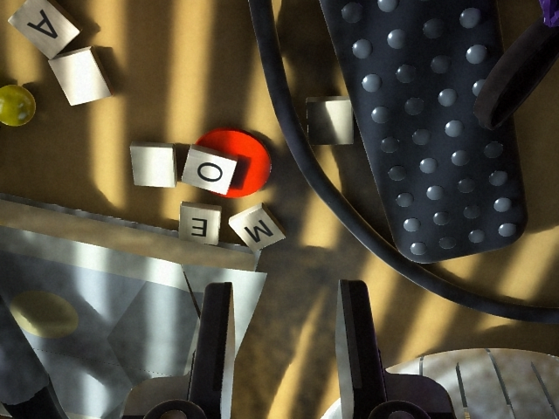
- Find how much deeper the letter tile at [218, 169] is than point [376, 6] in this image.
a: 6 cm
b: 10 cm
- a
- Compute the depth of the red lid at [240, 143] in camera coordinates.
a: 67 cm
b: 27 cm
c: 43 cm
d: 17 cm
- b
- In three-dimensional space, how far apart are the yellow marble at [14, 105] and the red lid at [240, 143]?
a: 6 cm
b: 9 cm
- b
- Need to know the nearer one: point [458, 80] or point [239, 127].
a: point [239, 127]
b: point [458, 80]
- b
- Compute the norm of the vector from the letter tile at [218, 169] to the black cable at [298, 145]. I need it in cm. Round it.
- 4 cm
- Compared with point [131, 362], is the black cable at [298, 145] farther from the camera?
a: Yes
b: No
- b
